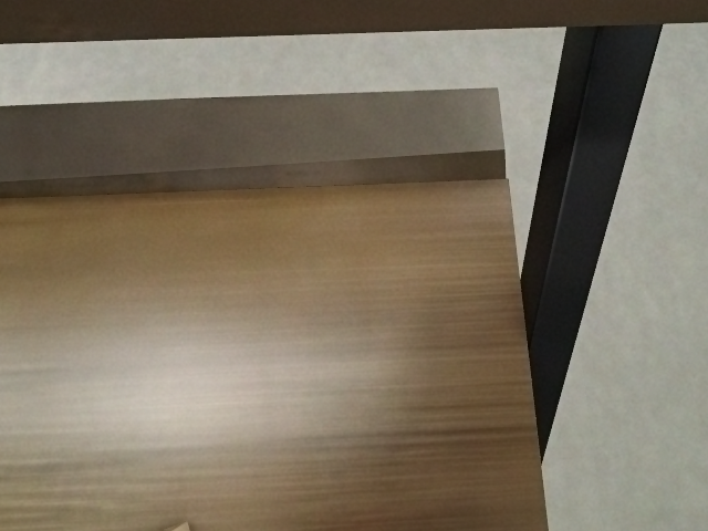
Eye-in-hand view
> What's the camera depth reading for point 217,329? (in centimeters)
About 19.2 cm.
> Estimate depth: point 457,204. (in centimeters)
About 20.5 cm.
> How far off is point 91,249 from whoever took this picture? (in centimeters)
About 19.7 cm.
